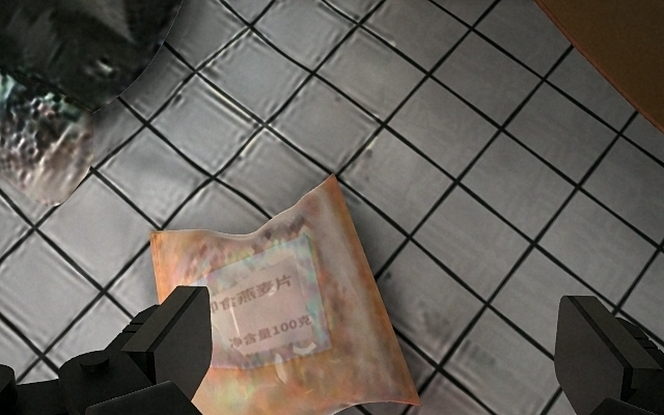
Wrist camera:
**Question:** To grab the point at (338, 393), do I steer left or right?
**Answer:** left

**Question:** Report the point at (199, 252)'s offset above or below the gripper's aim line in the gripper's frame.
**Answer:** 1.3 cm down

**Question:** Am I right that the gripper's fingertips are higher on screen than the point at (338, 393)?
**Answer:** yes

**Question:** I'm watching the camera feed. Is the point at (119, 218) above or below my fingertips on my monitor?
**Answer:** above

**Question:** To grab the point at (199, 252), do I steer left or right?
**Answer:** left

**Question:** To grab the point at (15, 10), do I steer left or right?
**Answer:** left

